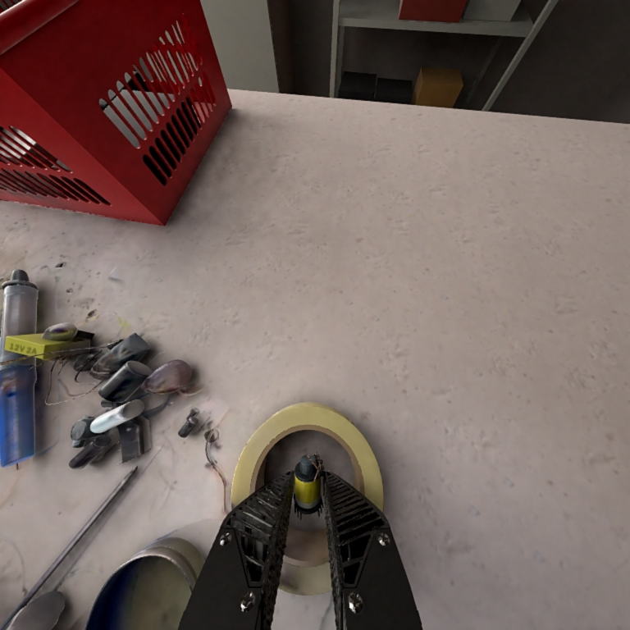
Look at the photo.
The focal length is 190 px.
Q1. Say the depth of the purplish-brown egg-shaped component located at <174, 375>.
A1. 16cm

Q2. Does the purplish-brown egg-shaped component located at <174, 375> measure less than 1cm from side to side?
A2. no

